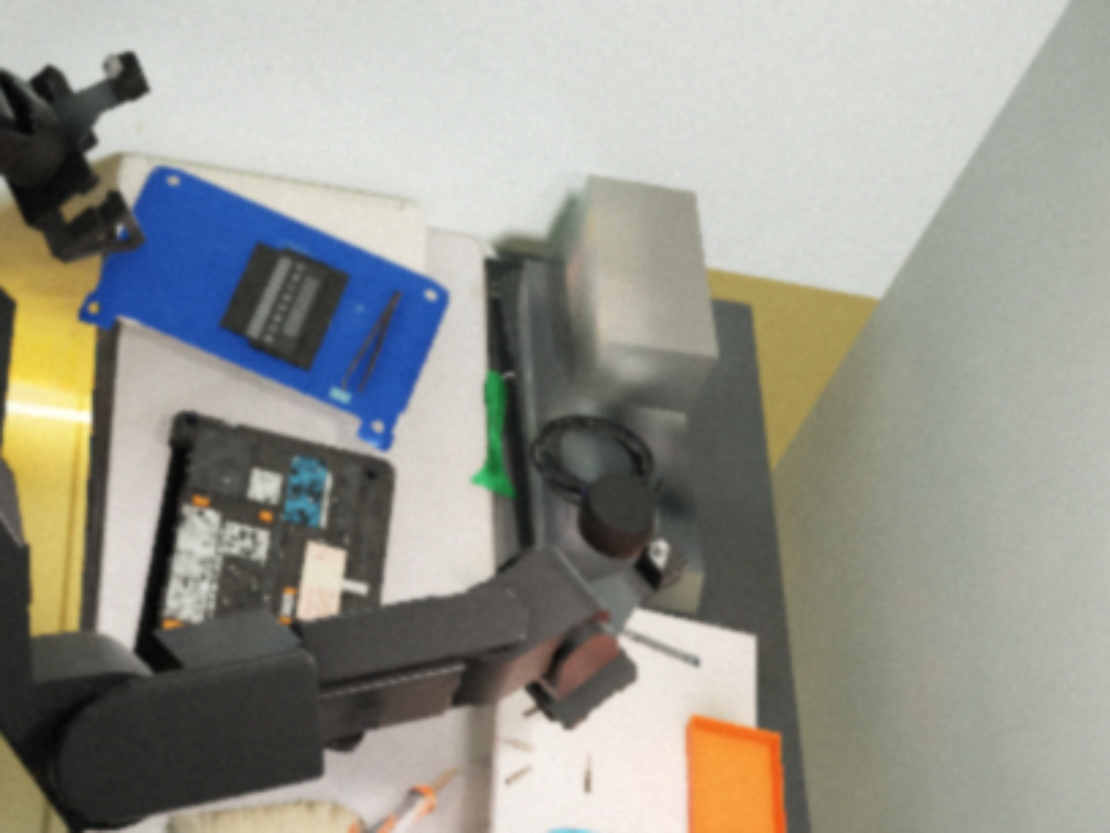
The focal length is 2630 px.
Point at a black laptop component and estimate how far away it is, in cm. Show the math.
Position in the image: (284, 328)
Opposite edges: (236, 283), (330, 323)
Size in pixels = √((330 - 236)² + (323 - 283)²) = 102 px
Real size ≈ 8.1 cm
Distance = focal length × real size / size in pixels = 2630 × 8.1 / 102 = 208.9 cm
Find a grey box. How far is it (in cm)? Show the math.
Position in the image: (635, 306)
Opposite edges: (628, 179), (651, 407)
Size in pixels = √((651 - 628)² + (407 - 179)²) = 229 px
Real size ≈ 19.1 cm
Distance = focal length × real size / size in pixels = 2630 × 19.1 / 229 = 219.4 cm
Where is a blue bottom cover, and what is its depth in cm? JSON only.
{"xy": [170, 270], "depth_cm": 208.9}
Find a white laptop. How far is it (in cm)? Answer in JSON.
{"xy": [387, 235], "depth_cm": 218.6}
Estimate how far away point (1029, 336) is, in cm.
203.6
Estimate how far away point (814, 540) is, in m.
2.407
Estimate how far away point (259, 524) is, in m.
1.992
